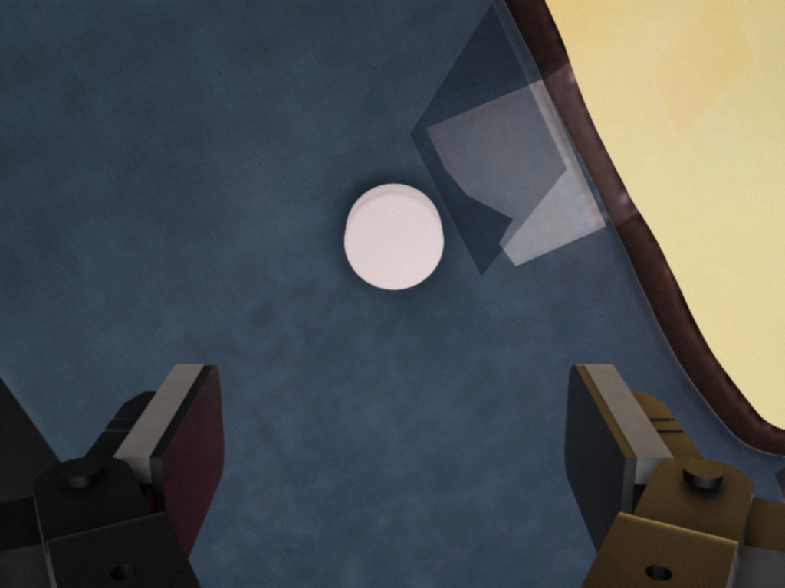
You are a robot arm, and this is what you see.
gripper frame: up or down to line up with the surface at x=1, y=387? Go down.
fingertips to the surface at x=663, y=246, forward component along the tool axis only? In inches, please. 5.5 in.
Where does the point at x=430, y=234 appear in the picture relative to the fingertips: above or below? The point at x=430, y=234 appears above the fingertips in the picture.
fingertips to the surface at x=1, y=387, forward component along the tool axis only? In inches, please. 10.9 in.
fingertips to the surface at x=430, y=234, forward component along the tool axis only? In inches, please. 4.9 in.
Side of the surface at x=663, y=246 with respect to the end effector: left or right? It's right for the surface at x=663, y=246.
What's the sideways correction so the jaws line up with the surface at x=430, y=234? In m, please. Just about 0.011 m to the right.
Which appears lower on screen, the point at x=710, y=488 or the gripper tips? The point at x=710, y=488 is lower in the picture.
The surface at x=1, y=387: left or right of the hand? Confirmed: left.
